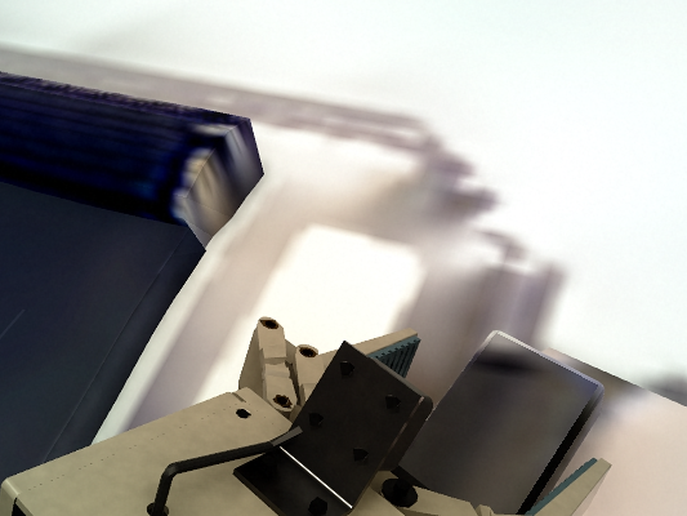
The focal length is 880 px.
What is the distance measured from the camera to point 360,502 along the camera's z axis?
0.232 metres

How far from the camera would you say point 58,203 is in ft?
1.605

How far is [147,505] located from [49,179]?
0.324 meters

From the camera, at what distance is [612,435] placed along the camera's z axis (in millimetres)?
375

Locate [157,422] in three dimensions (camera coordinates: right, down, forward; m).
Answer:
(-0.050, 0.044, 0.235)

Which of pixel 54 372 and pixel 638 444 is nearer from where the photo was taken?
pixel 638 444

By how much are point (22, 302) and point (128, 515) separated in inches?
10.71

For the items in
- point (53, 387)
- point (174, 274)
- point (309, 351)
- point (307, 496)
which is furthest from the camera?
point (174, 274)

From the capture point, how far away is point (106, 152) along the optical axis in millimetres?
475

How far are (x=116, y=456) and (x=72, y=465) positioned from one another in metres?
0.011

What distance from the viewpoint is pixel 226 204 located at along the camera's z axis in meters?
0.481

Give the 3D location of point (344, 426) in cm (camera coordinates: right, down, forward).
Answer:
(0.0, 4.4, 23.1)

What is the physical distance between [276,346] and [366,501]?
7.7 centimetres

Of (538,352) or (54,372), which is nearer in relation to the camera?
(538,352)

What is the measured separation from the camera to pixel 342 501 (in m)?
0.227

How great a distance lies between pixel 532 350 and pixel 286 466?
0.175 m

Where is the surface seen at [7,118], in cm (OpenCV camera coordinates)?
(-19.3, -8.0, 49.9)

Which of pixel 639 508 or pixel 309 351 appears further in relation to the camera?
pixel 639 508

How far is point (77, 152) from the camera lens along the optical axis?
48.2 centimetres

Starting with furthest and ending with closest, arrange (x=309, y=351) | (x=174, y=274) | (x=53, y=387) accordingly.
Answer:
(x=174, y=274) → (x=53, y=387) → (x=309, y=351)

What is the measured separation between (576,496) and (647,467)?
98 millimetres

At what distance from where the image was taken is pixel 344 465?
0.751ft

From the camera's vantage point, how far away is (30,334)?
1.424 feet
